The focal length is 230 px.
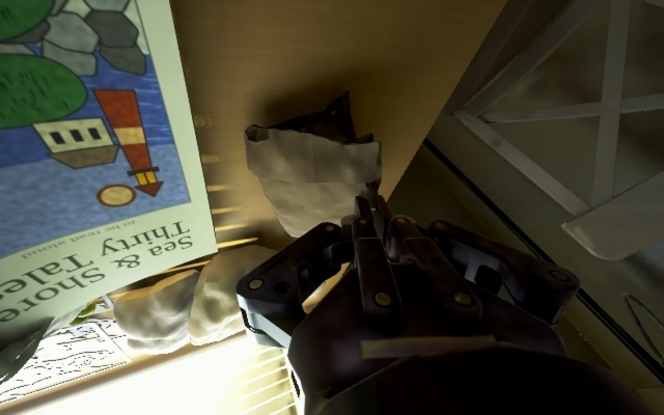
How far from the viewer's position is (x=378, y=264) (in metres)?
0.088

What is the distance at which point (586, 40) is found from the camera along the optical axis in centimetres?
59.2

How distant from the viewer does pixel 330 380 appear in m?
0.059

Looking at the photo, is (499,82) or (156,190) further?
(499,82)

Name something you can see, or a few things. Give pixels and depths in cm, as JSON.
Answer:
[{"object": "chair", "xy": [623, 220], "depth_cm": 41.9}, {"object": "crumpled paper", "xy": [324, 180], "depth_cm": 14.9}, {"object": "openwork floral panel", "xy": [62, 339], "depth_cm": 19.3}]

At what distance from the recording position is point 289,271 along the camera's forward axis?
91mm

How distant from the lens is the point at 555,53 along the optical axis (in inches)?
25.48

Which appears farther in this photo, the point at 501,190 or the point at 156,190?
the point at 501,190

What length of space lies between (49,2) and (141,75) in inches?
1.02

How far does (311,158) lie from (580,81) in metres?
0.868

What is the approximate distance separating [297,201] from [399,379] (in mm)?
148

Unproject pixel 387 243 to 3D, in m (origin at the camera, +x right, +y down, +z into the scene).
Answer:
(0.033, 0.021, 0.136)

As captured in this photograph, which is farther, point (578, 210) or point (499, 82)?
point (499, 82)

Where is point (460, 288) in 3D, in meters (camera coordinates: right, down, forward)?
(0.042, 0.027, 0.077)

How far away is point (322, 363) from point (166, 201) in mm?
131

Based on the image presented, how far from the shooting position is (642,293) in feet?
1.866

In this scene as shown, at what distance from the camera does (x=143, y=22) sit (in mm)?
82

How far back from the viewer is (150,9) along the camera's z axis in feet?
0.264
